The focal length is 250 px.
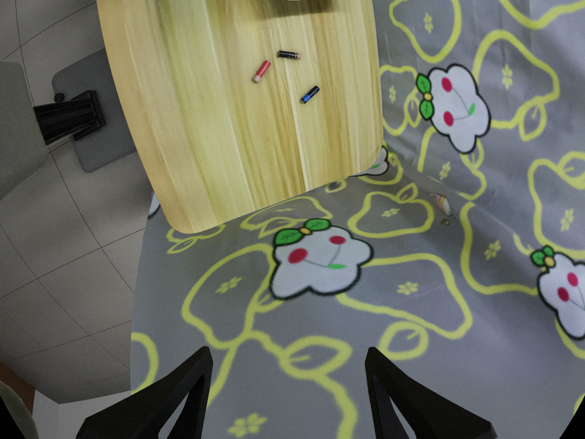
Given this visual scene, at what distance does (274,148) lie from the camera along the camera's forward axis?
0.556 m

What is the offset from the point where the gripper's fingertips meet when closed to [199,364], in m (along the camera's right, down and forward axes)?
(-0.040, -0.004, -0.018)

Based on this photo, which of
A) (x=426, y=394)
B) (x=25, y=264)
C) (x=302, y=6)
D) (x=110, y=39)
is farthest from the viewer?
(x=25, y=264)

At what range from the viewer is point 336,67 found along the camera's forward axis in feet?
1.692

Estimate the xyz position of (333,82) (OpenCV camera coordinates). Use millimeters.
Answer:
(96, -322, 531)

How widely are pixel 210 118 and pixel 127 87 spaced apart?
7.24 inches

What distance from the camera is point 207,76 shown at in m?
0.423

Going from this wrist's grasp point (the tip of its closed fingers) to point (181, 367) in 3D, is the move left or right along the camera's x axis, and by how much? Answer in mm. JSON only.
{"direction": "left", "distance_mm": 45}

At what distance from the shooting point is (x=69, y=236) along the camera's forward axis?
1027 millimetres

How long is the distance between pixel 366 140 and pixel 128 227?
1234 millimetres

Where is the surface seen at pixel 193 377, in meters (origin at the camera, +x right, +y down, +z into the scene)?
(-0.043, 0.068, 0.090)

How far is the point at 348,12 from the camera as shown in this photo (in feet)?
1.486

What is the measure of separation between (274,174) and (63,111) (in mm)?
627

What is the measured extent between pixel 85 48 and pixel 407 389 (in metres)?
1.417

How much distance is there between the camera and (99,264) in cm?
117.6

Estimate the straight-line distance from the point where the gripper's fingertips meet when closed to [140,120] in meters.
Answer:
0.490

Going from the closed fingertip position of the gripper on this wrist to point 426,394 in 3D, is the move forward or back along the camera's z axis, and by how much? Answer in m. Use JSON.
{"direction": "back", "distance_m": 0.049}

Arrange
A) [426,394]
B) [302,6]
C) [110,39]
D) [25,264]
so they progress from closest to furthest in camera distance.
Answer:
[426,394], [110,39], [302,6], [25,264]

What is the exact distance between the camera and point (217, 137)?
0.492 metres

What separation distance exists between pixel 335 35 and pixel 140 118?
45.9 cm

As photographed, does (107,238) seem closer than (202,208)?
No

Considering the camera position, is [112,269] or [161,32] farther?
[112,269]

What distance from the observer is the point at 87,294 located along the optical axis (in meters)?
1.210

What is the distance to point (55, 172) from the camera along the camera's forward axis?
86.3 centimetres

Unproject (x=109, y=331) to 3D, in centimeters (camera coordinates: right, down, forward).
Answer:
(-133.0, 81.4, 139.4)

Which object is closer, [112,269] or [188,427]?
[188,427]

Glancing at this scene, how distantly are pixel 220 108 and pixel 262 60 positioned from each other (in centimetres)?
13.3
